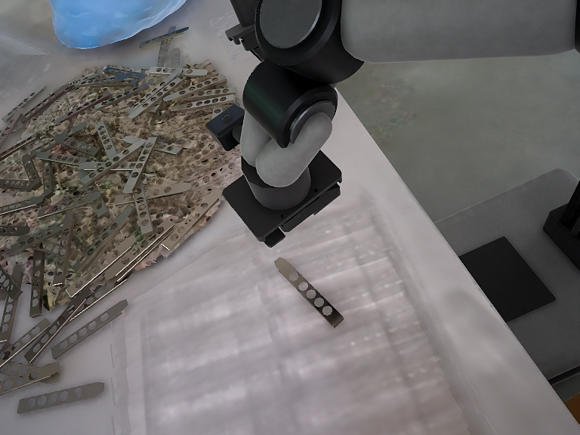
The camera sees the metal bracket at (33, 313) at a depth of 24.7 inches.
Pixel (519, 78) lies at roughly 66.9 inches from the camera.
The camera depth at pixel (564, 197) is 46.6 inches.
In the comparison between pixel (352, 61) and pixel (303, 389), the closer to the camera is pixel (352, 61).
In camera coordinates, pixel (235, 286) has a depth of 22.8 inches.
Looking through the camera, pixel (112, 281) is about 24.4 inches away.
